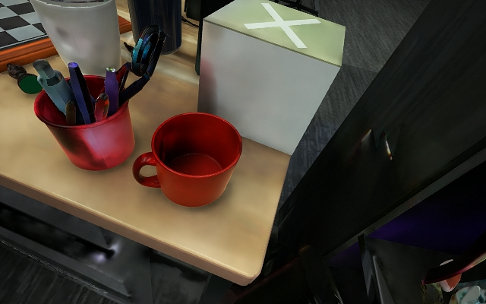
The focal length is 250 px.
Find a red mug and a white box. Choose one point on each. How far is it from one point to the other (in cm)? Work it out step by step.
Red mug: pixel (182, 166), depth ≈ 32.5 cm
White box: pixel (276, 89), depth ≈ 30.8 cm
Offset in the image plane ≈ 15.5 cm
Depth offset = 32.5 − 30.8 = 1.7 cm
Straight-line distance = √(offset in the image plane² + depth offset²) = √(15.5² + 1.7²) = 15.6 cm
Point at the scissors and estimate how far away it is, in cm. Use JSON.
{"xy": [145, 64], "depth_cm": 24.0}
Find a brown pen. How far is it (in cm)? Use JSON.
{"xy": [68, 110], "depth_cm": 20.6}
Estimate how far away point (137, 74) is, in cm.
23.2
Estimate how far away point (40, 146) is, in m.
0.310
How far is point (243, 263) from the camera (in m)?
0.270
